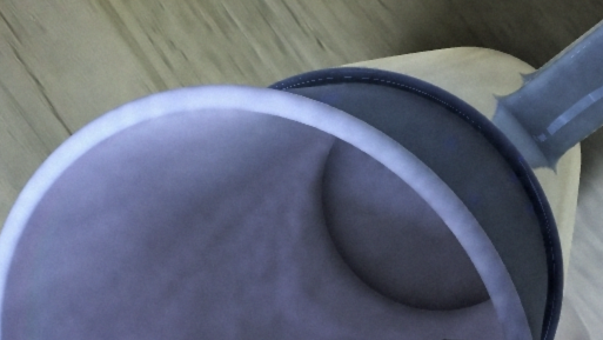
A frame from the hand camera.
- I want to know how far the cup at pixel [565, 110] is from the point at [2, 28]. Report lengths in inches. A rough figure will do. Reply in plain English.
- ~9 in
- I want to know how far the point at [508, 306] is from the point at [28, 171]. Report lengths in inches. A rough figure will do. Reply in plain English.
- ~11 in
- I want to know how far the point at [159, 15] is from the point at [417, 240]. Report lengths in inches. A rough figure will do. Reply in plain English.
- ~5 in
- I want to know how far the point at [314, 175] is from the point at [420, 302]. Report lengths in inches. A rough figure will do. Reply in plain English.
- ~2 in
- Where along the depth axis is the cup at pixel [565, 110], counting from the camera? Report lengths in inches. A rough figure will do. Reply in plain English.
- 9 in.
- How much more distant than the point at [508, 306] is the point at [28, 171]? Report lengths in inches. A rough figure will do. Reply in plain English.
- About 10 in.
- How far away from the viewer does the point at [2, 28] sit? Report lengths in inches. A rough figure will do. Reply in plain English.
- That's 15 in.
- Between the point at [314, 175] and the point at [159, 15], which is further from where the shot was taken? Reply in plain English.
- That would be the point at [159, 15].
